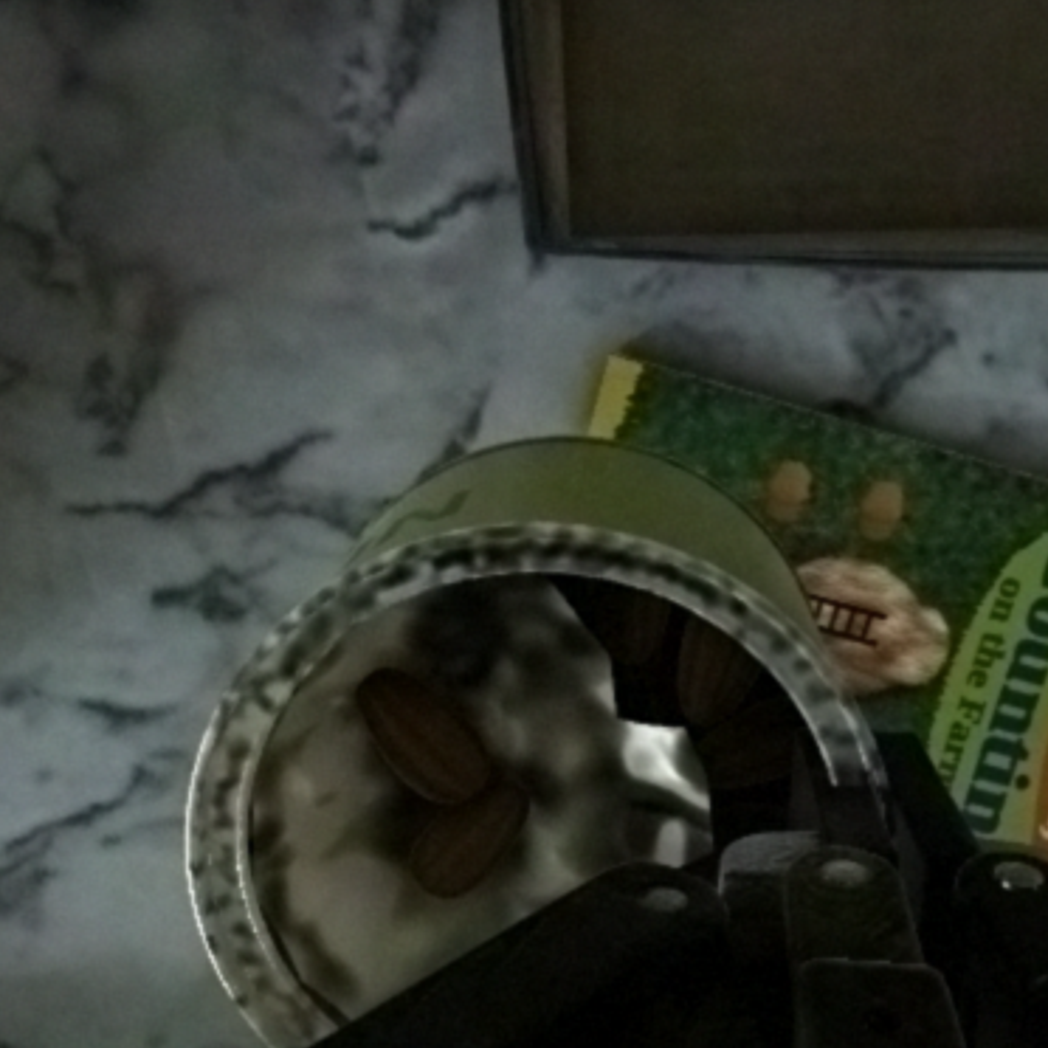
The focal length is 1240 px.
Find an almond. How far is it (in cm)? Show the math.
Location: (477, 846)
Edge pixels: (422, 888), (523, 787)
Span in the image = √((523 - 422)² + (888 - 787)²) = 143 px
Actual span ≈ 2.0 cm
Distance from the camera = focal length × actual span / span in the image = 1240 × 2.0 / 143 = 17.3 cm
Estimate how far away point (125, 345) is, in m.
0.34
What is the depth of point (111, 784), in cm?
37.5
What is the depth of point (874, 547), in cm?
35.4
